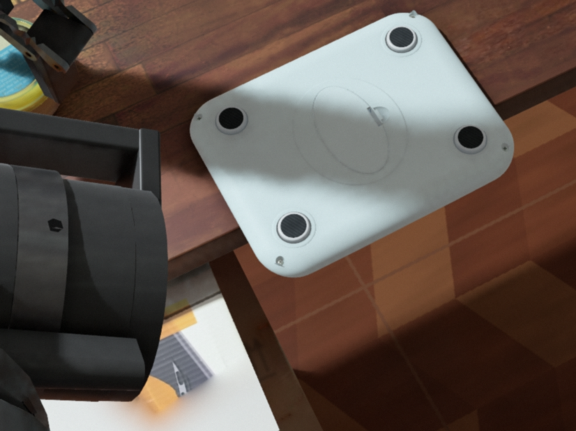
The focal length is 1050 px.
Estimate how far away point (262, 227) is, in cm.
63.2
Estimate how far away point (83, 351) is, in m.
0.274
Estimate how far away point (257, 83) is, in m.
0.675
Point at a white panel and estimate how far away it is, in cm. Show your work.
Location: (341, 115)
Endpoints: (313, 103), (387, 157)
Span in pixels = √((387 - 313)² + (157 - 103)²) = 92 px
Actual span ≈ 6.0 cm
Depth = focal length × actual span / span in pixels = 1050 × 6.0 / 92 = 68.5 cm
